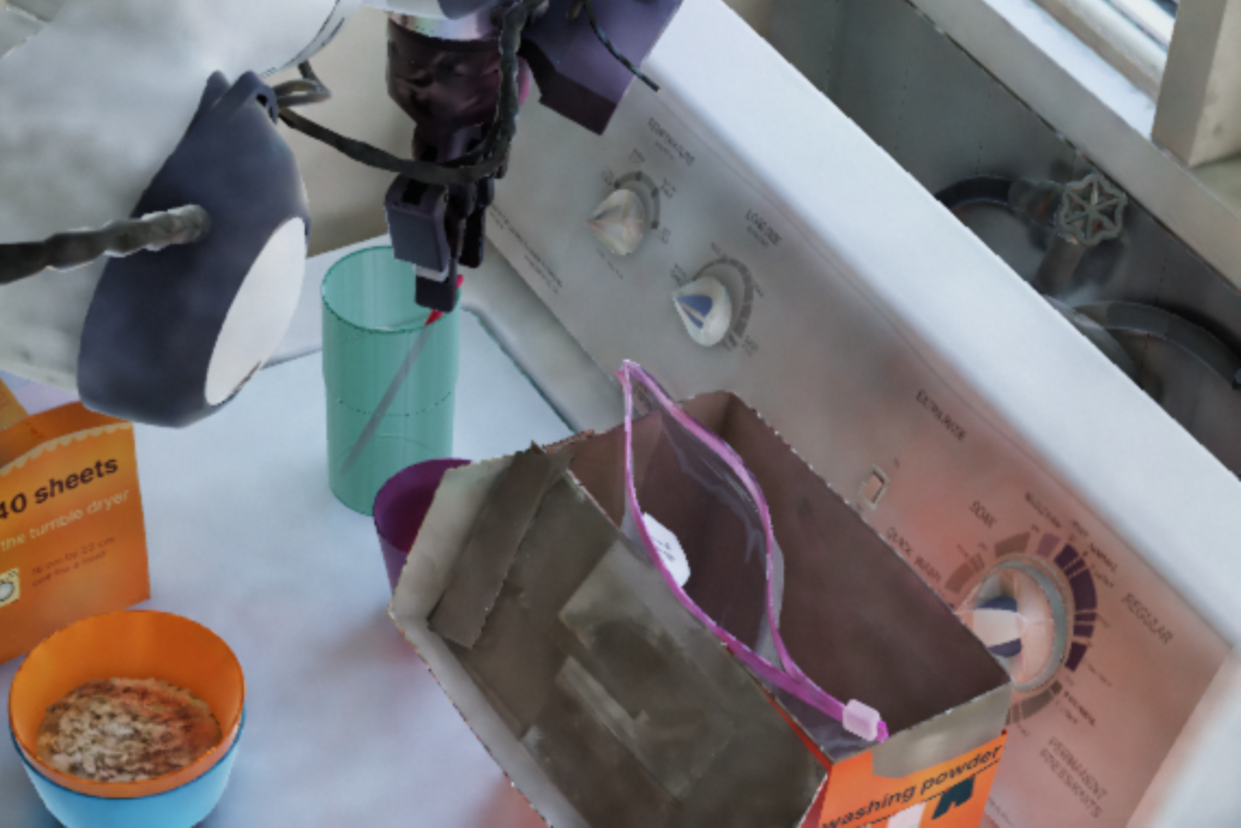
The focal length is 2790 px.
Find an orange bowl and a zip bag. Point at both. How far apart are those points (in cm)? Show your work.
Orange bowl: at (118, 643), depth ≈ 145.2 cm
Zip bag: at (695, 524), depth ≈ 137.1 cm
Gap in the image plane ≈ 30.3 cm
Depth gap = 145.2 - 137.1 = 8.1 cm
Straight-line distance = √(gap in the image plane² + depth gap²) = √(30.3² + 8.1²) = 31.4 cm
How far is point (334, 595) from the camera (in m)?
1.546
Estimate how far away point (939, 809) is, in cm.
125.9
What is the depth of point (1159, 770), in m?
1.334
